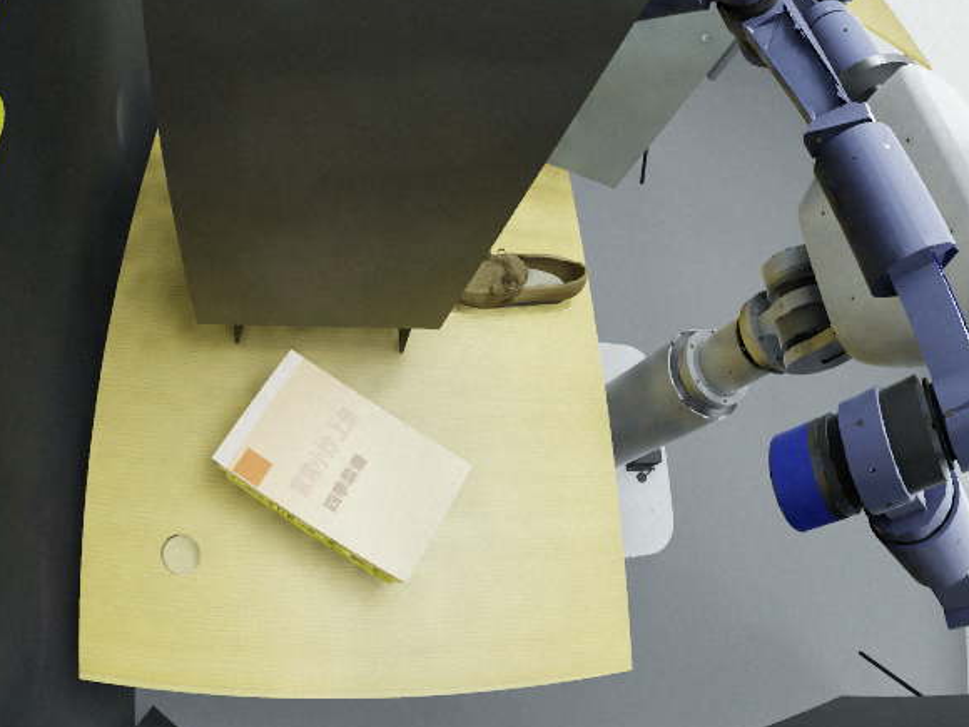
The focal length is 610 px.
Tell me the distance from the viewpoint to the beige book at pixel (x=341, y=458). (Unit: cm) No need to be exact. Digits only. 70
Can you measure the brown shoe at pixel (x=517, y=278) to the beige book at pixel (x=341, y=458) (cm)? No need to be exact. Digits only. 40
The brown shoe at pixel (x=517, y=278) is how far from the camera (cm)? No need to be exact. Digits only. 93
Length of the beige book at pixel (x=341, y=458) (longest side) (cm)? No need to be exact. Digits only. 27
